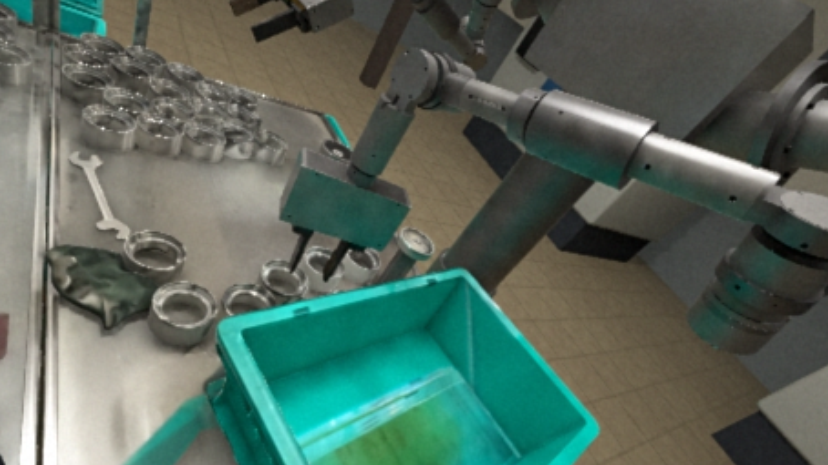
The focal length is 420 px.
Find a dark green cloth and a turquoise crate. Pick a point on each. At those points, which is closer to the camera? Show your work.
Dark green cloth: at (113, 290), depth ≈ 49.6 cm
Turquoise crate: at (402, 456), depth ≈ 55.5 cm
Comparison: 49.6 < 55.5
Answer: dark green cloth
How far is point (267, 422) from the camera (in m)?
0.366
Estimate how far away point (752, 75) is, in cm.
53.5
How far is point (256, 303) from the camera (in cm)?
60.1
